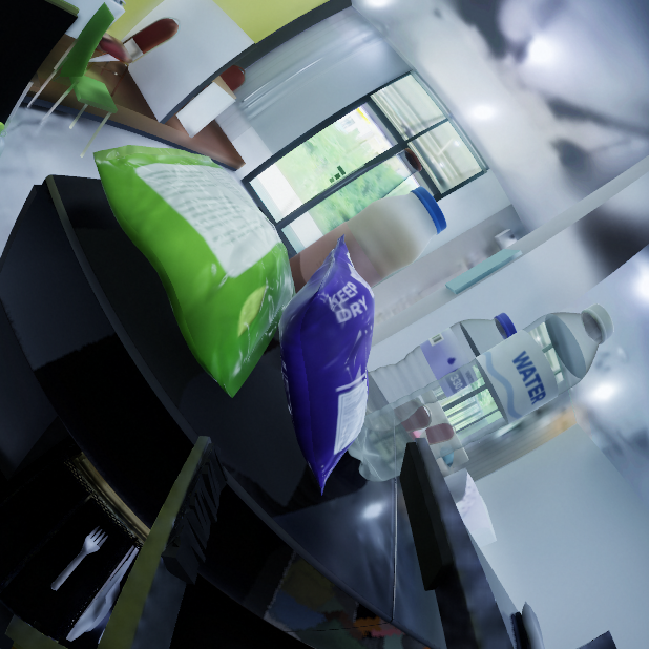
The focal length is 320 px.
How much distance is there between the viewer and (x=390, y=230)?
24.2 centimetres

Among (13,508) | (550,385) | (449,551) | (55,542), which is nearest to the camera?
(449,551)

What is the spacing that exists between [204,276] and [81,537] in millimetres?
458

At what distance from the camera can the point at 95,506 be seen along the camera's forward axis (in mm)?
333

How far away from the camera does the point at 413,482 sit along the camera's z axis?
0.294 feet

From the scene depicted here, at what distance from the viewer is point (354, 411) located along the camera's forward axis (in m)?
0.172

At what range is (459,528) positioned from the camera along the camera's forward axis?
0.216ft

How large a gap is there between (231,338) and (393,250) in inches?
6.49

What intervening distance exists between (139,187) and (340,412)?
148 mm

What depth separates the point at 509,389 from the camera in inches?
7.74

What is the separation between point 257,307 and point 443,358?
0.203m

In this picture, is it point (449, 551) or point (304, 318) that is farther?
point (304, 318)

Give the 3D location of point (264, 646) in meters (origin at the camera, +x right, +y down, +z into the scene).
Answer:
(-0.116, 0.624, 0.386)

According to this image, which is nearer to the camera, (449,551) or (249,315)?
(449,551)

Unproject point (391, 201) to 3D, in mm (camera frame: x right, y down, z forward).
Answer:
(55, -103, 248)

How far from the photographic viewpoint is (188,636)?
0.303 metres

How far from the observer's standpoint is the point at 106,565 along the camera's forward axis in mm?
284
